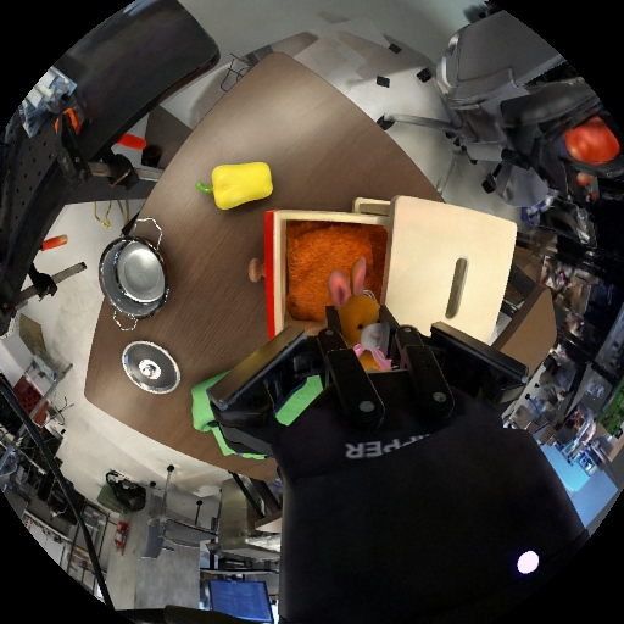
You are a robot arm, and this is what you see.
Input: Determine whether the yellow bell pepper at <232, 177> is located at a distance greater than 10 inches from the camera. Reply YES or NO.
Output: NO
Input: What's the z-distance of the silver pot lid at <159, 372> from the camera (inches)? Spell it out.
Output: Twelve inches
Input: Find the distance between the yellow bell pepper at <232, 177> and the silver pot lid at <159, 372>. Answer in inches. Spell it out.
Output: Eleven inches
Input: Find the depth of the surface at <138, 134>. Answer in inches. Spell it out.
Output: Twenty-five inches
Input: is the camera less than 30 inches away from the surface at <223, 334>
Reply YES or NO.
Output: YES
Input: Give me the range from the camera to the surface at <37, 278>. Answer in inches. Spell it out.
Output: Nine inches
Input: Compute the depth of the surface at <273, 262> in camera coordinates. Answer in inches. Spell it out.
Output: Seven inches
